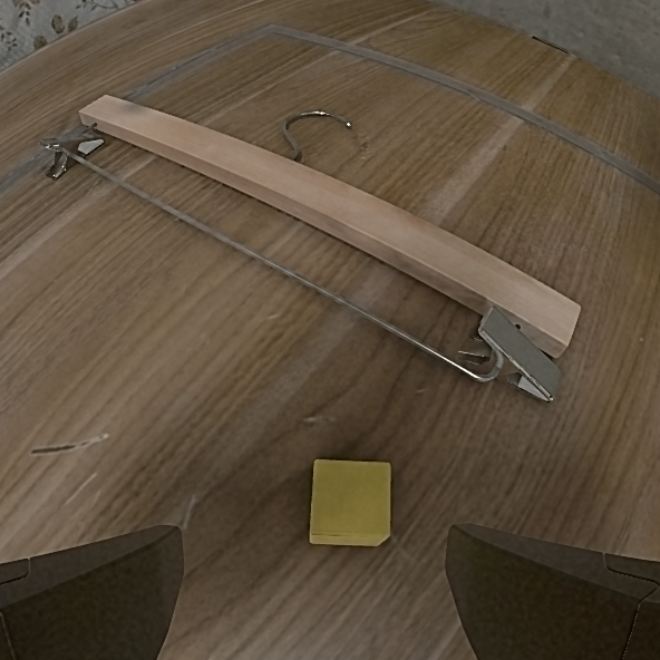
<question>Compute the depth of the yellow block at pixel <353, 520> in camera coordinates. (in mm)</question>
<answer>It's 138 mm away.</answer>
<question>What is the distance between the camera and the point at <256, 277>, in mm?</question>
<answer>Depth: 222 mm.</answer>
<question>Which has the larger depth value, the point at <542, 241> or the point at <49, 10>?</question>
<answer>The farther one is the point at <49, 10>.</answer>
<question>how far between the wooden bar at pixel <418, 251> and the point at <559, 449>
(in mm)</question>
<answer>Looks like 110 mm.</answer>
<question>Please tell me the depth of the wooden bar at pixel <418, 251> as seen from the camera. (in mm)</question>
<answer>Maybe 214 mm.</answer>
